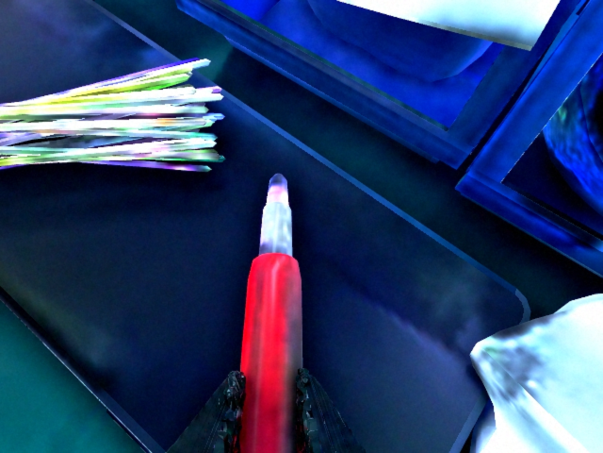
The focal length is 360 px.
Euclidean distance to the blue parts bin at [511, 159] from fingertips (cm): 9.4
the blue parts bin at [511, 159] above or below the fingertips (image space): above
